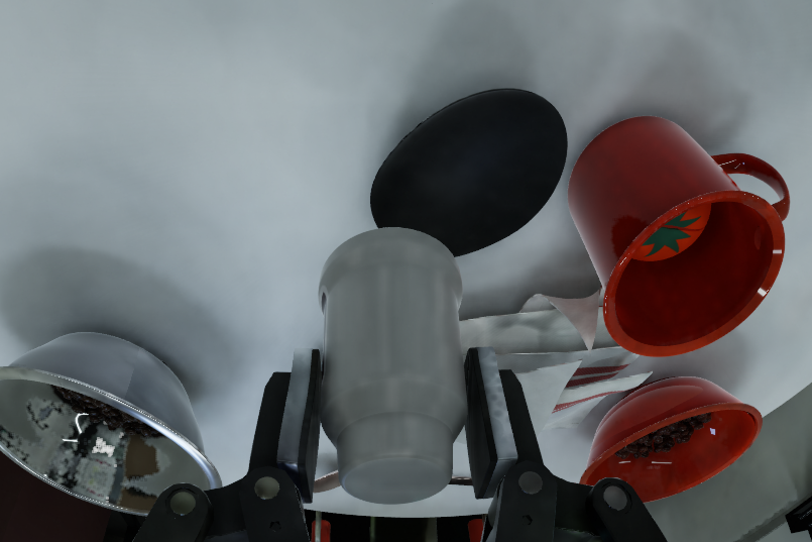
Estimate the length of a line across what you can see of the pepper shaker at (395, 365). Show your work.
Real size ≈ 3.6 cm
Edge pixels: (321, 367), (463, 364)
Apparent size = √((463 - 321)² + (367 - 364)²) = 142 px
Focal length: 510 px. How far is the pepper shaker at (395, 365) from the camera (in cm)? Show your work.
Depth = focal length × real size / apparent size = 510 × 3.6 / 142 = 12.9 cm
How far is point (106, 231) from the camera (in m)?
0.27
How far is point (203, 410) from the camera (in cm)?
39.3
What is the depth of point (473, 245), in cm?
25.3
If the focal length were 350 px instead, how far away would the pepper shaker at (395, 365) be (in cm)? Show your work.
Depth = focal length × real size / apparent size = 350 × 3.6 / 142 = 8.9 cm
